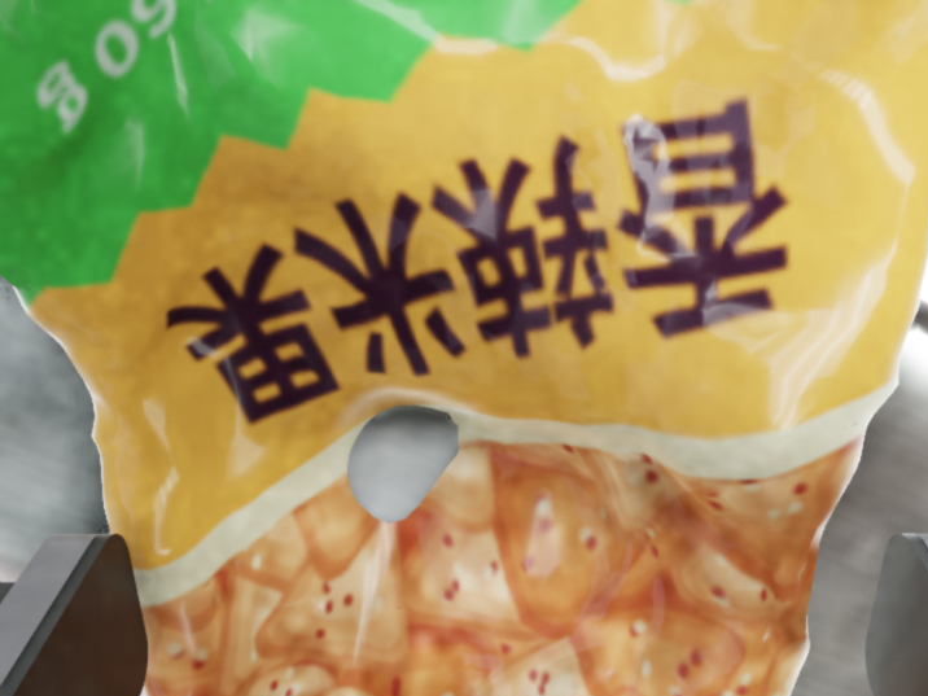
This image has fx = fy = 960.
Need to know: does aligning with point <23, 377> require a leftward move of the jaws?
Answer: yep
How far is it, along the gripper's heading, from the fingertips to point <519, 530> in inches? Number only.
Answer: 0.3
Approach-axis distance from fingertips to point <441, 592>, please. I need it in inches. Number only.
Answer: 0.4
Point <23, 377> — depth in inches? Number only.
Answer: 4.7
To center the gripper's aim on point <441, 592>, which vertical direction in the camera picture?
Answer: down
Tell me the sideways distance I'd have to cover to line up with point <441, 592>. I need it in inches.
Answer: 0.3 left
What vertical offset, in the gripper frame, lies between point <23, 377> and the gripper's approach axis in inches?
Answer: 0.7 up
